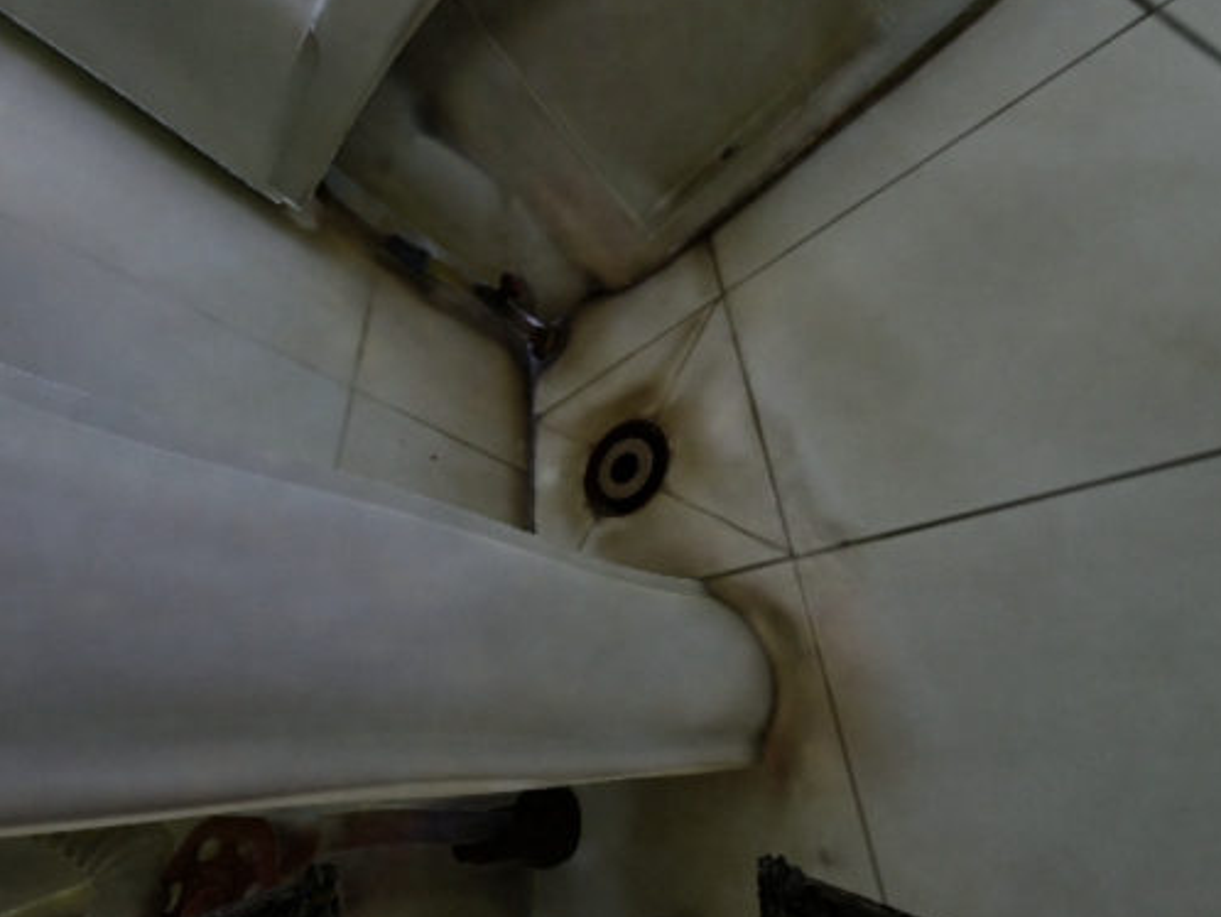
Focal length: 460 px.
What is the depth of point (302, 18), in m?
0.336
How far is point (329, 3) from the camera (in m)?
0.325
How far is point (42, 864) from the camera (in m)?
0.243
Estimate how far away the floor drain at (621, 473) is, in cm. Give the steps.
True size ~ 12.1 cm
Edge pixels: (590, 505), (664, 431)
Apparent size = sqrt((664 - 590)**2 + (505 - 431)**2) = 105 px
Depth = focal length * true size / apparent size = 460 * 12.1 / 105 = 53.0 cm
